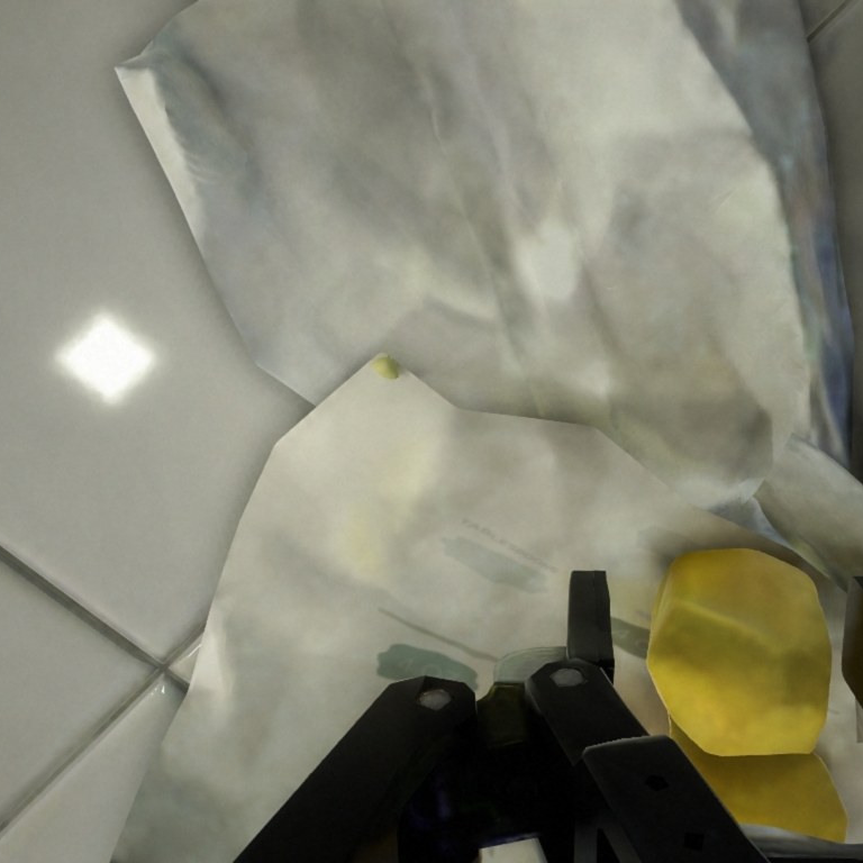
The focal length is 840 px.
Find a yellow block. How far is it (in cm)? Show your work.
Location: (755, 646)
Edges: (738, 548), (738, 754)
Size in the image = 754 - 548 = 206 px
Real size ≈ 3.9 cm
Depth = focal length × real size / size in the image = 840 × 3.9 / 206 = 15.9 cm
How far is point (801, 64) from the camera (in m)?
0.159
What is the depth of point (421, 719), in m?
0.110
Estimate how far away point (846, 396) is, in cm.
17.9
